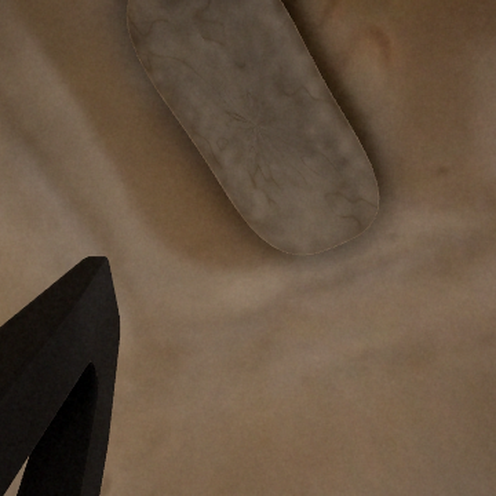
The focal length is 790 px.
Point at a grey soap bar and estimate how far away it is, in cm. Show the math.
Pixel: (298, 163)
Edges: (195, 144), (320, 75)
Span in the image = √((320 − 195)² + (144 − 75)²) = 143 px
Actual span ≈ 3.9 cm
Distance = focal length × actual span ÷ span in the image = 790 × 3.9 ÷ 143 = 21.5 cm
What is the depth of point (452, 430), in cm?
21.9
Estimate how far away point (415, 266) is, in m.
0.24
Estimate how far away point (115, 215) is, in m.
0.24
